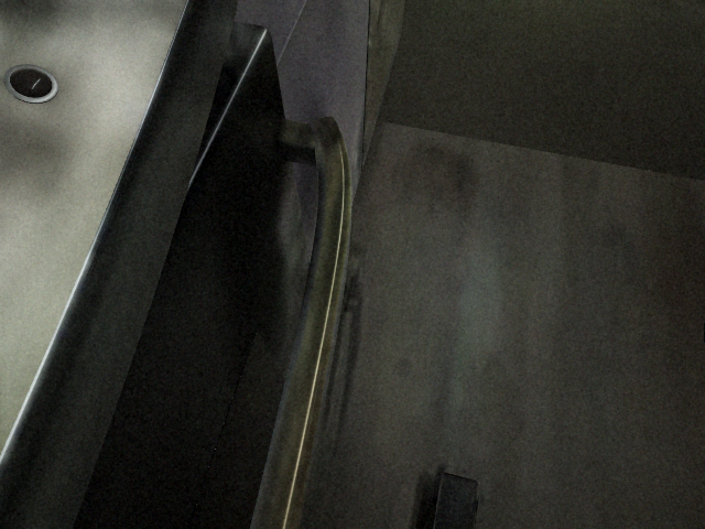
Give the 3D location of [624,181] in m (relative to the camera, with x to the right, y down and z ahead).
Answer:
(0.736, -0.225, 1.197)

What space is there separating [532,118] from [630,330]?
65.6 centimetres

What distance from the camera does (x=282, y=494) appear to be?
0.17 meters

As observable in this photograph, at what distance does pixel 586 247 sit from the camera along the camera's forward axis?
110.3cm

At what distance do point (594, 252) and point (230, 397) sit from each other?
1066 mm

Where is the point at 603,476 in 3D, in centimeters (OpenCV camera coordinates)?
(49.3, 41.7, 86.9)

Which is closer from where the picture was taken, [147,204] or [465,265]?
[147,204]

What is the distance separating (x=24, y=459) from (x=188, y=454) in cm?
16.5

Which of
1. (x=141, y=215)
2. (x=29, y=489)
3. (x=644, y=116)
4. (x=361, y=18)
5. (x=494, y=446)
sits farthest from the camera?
(x=644, y=116)

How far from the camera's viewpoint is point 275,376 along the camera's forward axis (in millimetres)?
398

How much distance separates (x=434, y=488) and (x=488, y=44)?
4.344ft

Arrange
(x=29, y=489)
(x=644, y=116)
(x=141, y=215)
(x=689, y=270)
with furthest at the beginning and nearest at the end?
(x=644, y=116) → (x=689, y=270) → (x=141, y=215) → (x=29, y=489)

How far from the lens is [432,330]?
3.285ft

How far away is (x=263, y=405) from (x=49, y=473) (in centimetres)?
29.4

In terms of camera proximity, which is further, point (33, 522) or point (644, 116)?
point (644, 116)

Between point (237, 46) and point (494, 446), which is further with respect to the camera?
point (494, 446)

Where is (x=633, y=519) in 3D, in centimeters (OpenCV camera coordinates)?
(53.3, 48.3, 83.6)

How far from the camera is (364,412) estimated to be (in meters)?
0.92

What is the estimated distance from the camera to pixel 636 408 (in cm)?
92.9

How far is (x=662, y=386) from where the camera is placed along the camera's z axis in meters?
0.95

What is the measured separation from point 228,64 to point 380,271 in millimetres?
877

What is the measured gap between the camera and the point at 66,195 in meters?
0.09

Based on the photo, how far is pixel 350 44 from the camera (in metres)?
0.60
